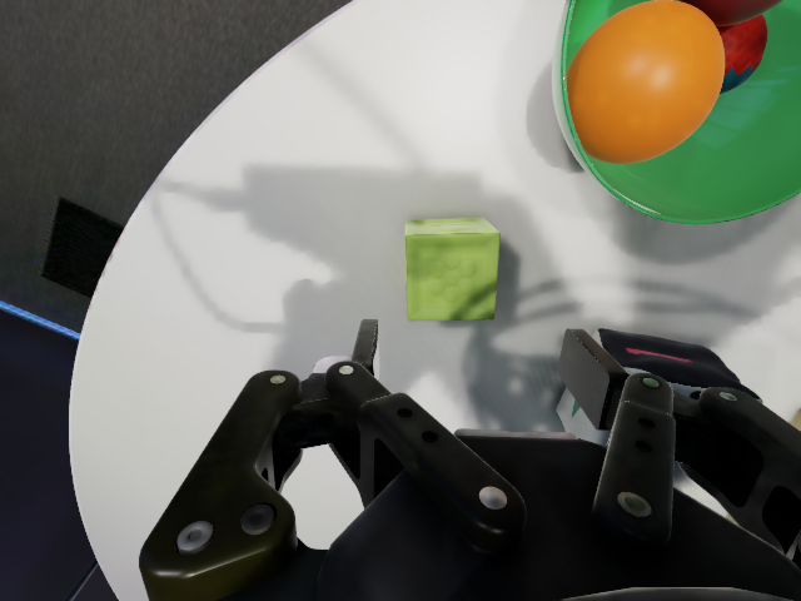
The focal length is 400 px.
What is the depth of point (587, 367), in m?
0.139
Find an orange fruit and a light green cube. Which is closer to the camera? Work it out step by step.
Orange fruit: pixel (677, 80), depth ≈ 17.0 cm
Light green cube: pixel (461, 268), depth ≈ 23.4 cm
Depths: 17.0 < 23.4
Closer: orange fruit
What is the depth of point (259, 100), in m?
0.250
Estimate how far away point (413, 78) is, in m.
0.245
